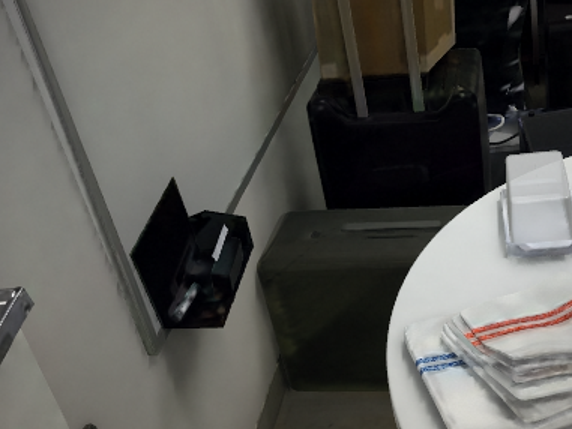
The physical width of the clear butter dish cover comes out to 80 mm.
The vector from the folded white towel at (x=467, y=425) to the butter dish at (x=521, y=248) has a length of 310 mm.
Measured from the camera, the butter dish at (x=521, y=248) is 1032 mm away.
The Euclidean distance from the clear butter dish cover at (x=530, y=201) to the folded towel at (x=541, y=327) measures 205 mm.
